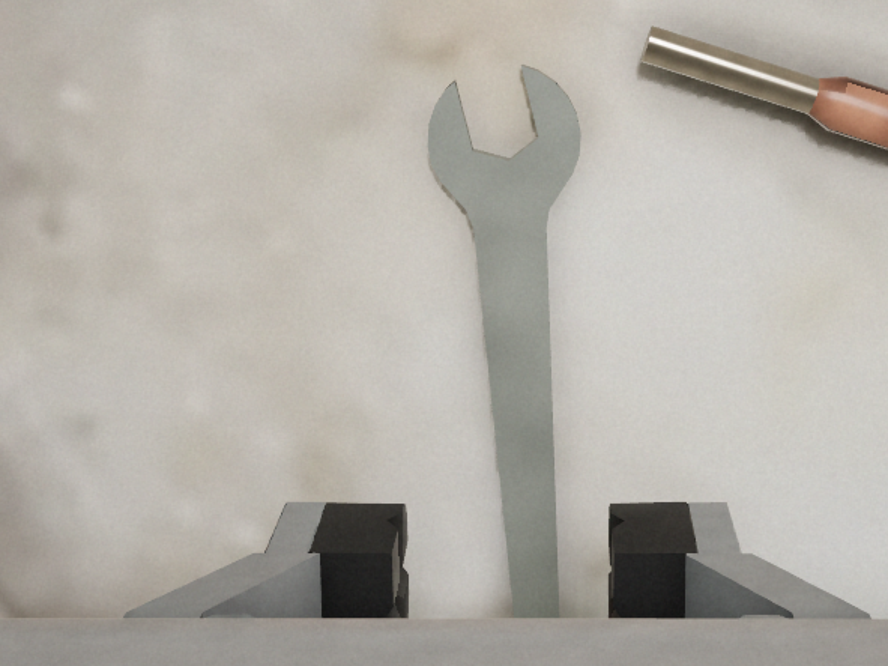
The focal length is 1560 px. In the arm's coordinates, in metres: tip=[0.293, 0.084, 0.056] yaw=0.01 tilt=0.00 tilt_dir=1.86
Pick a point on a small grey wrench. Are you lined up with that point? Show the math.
Small grey wrench: at (516, 304)
Spot straight below the gripper: (521, 380)
Error right in the image ≈ 0.000 m
Error up in the image ≈ 0.013 m
Image right, in the arm's axes = (cos(yaw), sin(yaw)) = (cos(0.01), sin(0.01)) = (1.000, 0.010)
Image up, in the arm's axes = (-sin(yaw), cos(yaw)) = (-0.010, 1.000)
Move = error right × image right + error up × image up = 0.000 × (1.000, 0.010) + 0.013 × (-0.010, 1.000) = (0.000, 0.013) m
Target = tip + move = (0.293, 0.084) + (0.000, 0.013) = (0.293, 0.097) m
Length of the move = √(0.000² + 0.013²) = 0.013 m
Lined up (within 0.02 m)? 0.013 < 0.02, so yes
